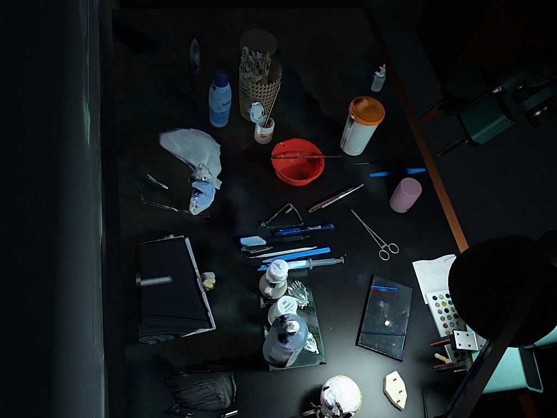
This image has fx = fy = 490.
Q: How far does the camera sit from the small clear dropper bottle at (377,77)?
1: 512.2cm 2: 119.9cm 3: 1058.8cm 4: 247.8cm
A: 2
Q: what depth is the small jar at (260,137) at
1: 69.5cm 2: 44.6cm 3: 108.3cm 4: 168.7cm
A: 3
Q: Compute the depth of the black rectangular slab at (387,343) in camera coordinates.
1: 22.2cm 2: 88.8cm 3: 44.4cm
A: 2
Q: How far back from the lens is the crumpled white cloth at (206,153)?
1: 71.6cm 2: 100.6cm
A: 2
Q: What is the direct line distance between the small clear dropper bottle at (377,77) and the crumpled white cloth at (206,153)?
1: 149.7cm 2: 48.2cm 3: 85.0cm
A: 2
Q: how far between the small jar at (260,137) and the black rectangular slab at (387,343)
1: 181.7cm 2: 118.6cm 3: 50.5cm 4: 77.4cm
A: 3
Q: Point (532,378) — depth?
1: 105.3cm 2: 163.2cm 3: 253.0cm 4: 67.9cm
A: 4
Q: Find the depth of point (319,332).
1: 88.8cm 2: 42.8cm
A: 1
